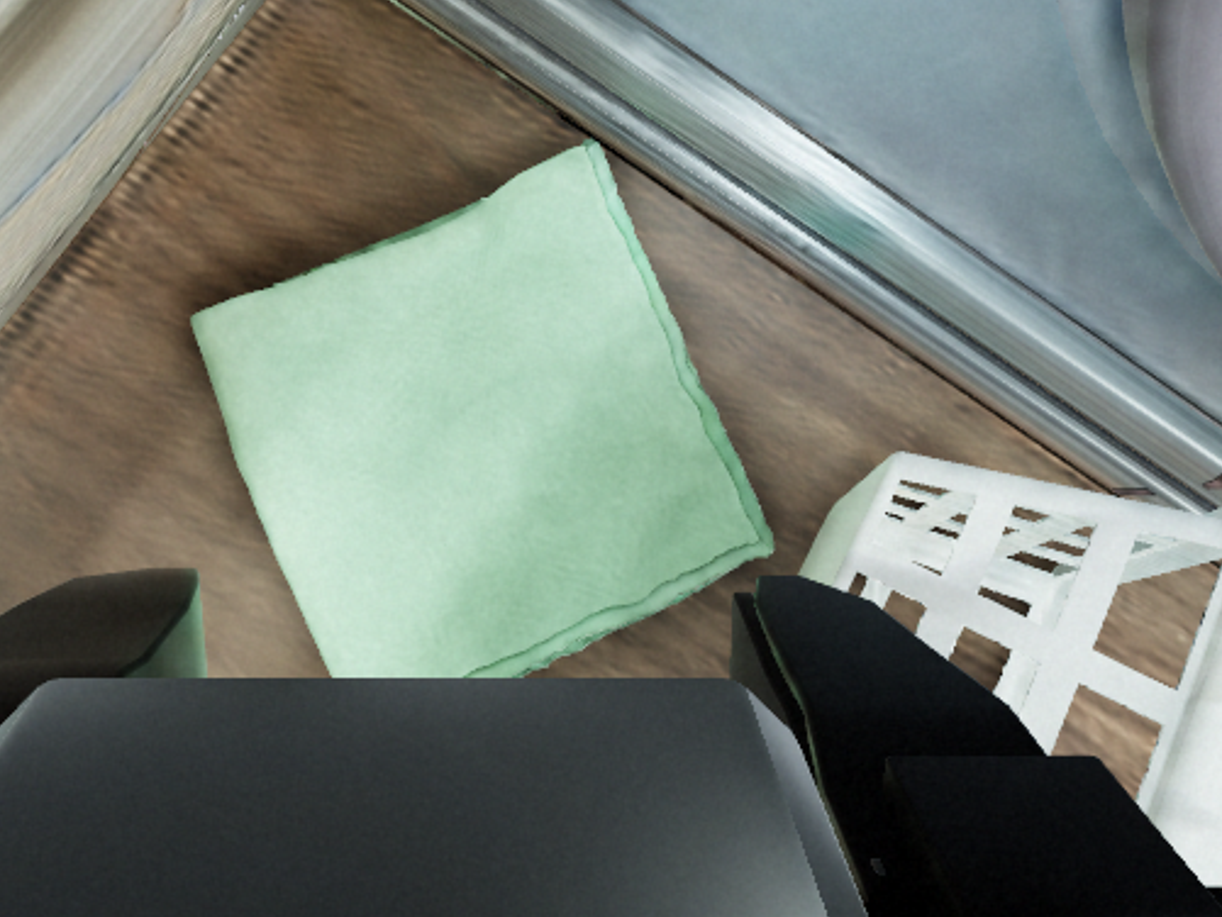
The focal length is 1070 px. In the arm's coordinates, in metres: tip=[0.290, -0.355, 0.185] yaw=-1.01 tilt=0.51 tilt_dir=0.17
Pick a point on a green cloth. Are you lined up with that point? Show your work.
Green cloth: pixel (423, 501)
Spot straight below the gripper: (368, 566)
Error right in the image ≈ 0.011 m
Error up in the image ≈ 0.013 m
Image right, in the arm's axes = (cos(yaw), sin(yaw)) = (cos(-1.01), sin(-1.01)) = (0.532, -0.847)
Image up, in the arm's axes = (-sin(yaw), cos(yaw)) = (0.847, 0.532)
Move = error right × image right + error up × image up = 0.011 × (0.532, -0.847) + 0.013 × (0.847, 0.532) = (0.017, -0.002) m
Goal = tip + move = (0.290, -0.355) + (0.017, -0.002) = (0.307, -0.357) m
Distance to move = √(0.017² + (-0.002)²) = 0.017 m
Lined up (within 0.02 m)? 0.017 < 0.02, so yes
